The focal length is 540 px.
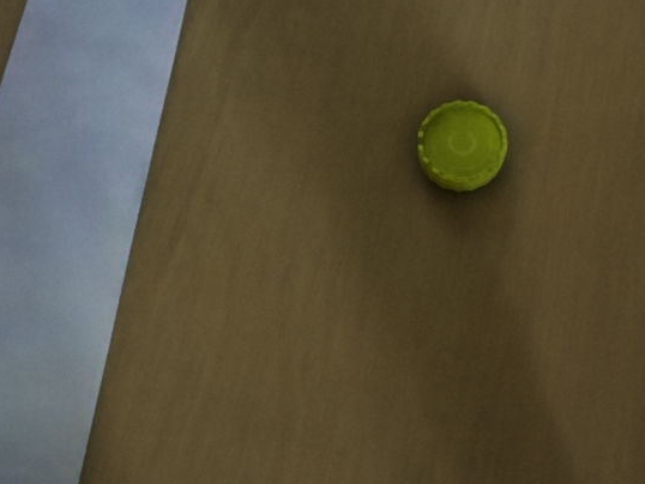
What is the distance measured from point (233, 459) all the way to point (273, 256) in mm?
69

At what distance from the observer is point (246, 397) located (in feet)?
0.634

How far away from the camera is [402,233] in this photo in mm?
196

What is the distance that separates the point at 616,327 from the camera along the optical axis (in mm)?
175

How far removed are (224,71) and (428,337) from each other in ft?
0.441

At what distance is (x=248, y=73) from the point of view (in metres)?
0.223

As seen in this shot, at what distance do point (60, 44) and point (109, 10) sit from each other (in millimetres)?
25

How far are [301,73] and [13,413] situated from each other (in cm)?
16.2

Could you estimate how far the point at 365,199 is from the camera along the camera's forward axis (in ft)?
0.661

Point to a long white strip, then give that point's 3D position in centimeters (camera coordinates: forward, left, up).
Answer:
[35, 195], at (22.6, 11.1, 1.9)

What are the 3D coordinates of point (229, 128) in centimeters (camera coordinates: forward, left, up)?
(21.9, 3.6, 4.6)

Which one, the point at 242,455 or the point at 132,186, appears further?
the point at 132,186

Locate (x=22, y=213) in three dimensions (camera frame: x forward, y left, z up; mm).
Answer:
(225, 115, 12)

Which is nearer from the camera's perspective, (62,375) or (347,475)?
(347,475)

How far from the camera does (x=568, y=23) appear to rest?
0.664 ft

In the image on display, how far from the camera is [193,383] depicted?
0.198 meters

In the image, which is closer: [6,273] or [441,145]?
[441,145]

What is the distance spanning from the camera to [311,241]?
0.662ft
